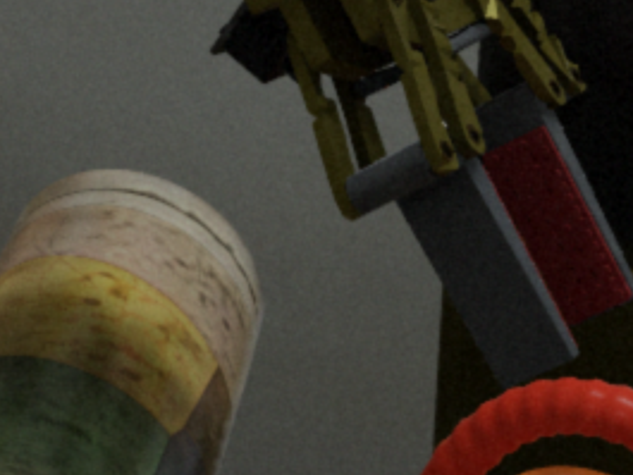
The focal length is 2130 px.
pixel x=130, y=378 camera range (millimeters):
702
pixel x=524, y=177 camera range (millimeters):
616
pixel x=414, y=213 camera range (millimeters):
566
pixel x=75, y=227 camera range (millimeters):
771
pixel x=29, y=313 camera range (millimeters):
722
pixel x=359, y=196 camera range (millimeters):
547
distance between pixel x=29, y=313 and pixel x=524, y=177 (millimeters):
194
